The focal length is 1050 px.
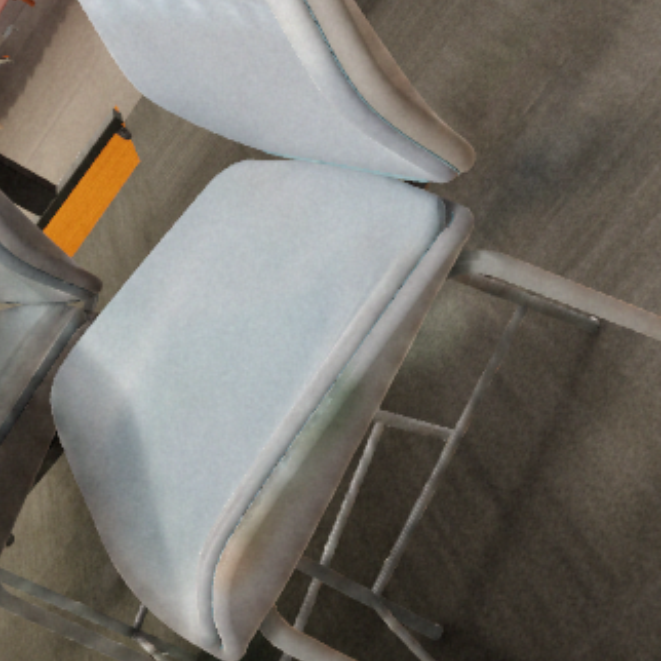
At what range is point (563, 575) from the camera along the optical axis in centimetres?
135.0

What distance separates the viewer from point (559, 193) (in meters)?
1.691

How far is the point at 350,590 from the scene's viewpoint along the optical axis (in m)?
1.351

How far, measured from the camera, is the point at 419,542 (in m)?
1.581

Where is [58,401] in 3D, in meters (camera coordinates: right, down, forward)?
(-0.292, 0.075, 1.125)

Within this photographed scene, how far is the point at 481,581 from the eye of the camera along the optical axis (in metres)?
1.452

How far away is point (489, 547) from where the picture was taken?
1469 millimetres

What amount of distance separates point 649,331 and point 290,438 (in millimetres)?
348

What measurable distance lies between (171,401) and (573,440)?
0.641m

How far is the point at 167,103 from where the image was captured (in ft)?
3.621

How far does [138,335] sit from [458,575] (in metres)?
0.636

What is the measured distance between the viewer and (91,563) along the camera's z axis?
7.798ft

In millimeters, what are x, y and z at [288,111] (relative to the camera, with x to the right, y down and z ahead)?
(-38, -197, 938)

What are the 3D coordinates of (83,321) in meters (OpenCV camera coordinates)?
(-0.311, -0.012, 1.314)

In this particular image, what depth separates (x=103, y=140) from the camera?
8.764 feet
